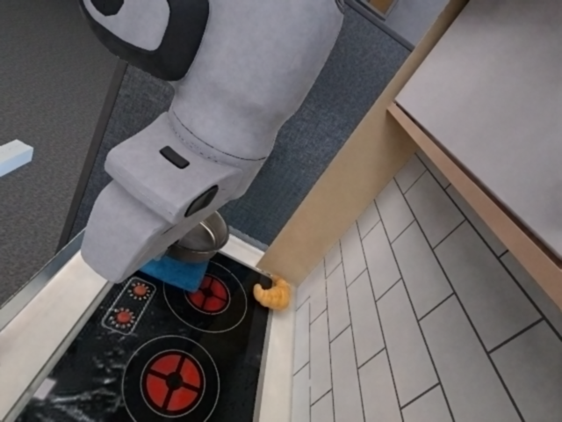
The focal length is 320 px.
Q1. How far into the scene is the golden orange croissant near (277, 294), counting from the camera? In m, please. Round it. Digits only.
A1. 0.43

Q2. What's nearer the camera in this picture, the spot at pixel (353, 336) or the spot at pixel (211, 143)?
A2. spot at pixel (211, 143)

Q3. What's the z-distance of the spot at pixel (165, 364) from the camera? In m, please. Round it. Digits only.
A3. 0.31

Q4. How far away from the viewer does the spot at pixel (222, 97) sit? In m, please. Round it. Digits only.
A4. 0.22

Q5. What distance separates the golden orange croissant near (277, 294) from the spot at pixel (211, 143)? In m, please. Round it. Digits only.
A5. 0.26

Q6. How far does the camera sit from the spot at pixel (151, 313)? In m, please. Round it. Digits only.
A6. 0.34

